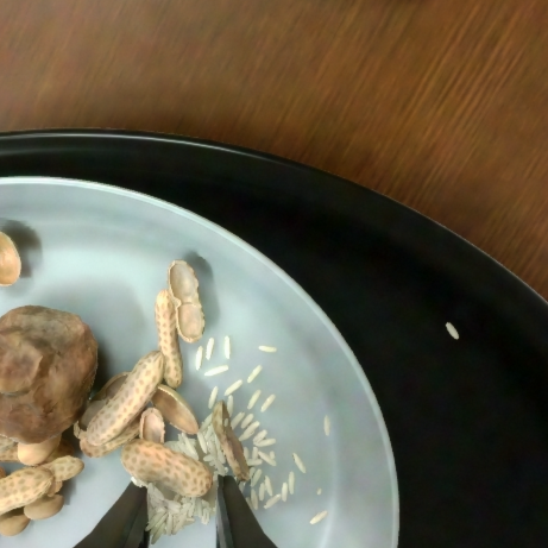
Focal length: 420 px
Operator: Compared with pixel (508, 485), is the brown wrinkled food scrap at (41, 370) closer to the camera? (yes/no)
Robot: yes
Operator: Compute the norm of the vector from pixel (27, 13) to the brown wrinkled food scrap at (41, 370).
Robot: 98 millimetres
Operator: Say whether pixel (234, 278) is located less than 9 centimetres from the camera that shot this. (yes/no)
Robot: no
